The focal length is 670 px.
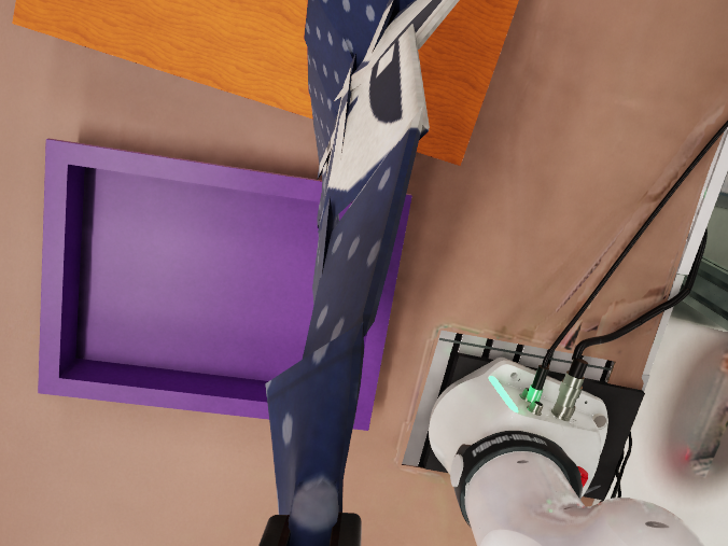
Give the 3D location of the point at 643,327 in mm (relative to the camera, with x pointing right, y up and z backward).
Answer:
(351, -69, -841)

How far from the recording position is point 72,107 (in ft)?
2.378

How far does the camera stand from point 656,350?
2.797 feet

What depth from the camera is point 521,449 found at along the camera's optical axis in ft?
2.270

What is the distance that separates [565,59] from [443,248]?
9.83 inches

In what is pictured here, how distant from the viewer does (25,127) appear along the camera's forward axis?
72.8 centimetres

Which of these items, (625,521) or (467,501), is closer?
(625,521)

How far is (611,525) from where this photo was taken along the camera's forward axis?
486mm

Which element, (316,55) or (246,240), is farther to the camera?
(246,240)

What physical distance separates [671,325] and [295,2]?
0.796 metres

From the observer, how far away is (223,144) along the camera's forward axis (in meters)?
0.745

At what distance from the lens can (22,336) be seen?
2.621 feet

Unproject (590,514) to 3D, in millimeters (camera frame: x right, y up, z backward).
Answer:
(174, -185, -516)

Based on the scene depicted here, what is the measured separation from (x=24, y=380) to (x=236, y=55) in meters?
0.473

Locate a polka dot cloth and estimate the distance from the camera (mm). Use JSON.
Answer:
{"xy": [364, 100], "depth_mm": 296}

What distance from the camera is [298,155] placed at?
2.472 feet

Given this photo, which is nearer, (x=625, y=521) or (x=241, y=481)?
(x=625, y=521)

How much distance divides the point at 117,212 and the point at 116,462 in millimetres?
324
